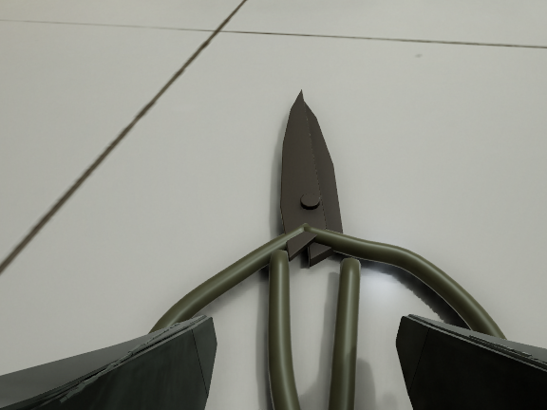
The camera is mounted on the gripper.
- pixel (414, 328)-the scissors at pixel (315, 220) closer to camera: Pixel (414, 328).
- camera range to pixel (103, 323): 12 centimeters.
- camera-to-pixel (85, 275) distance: 14 centimeters.
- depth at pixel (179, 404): 7 centimeters.
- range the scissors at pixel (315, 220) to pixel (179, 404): 8 centimeters.
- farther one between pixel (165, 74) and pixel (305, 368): Pixel (165, 74).
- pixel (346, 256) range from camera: 14 centimeters.
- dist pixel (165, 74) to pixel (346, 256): 19 centimeters.
